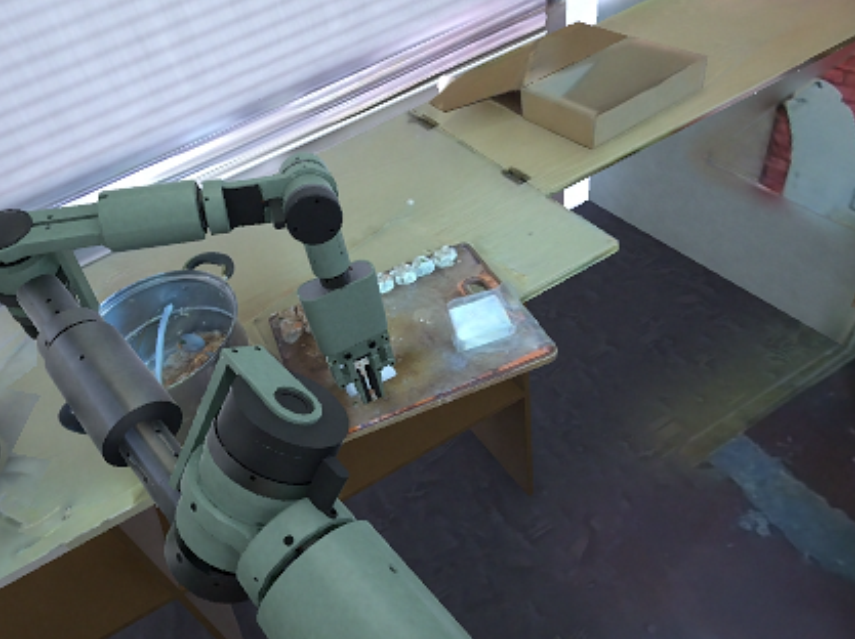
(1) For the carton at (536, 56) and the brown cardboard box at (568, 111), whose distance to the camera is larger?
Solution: carton
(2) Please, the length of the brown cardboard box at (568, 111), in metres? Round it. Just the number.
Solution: 0.3
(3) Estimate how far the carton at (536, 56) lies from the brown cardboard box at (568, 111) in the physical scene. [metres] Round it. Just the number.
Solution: 0.3
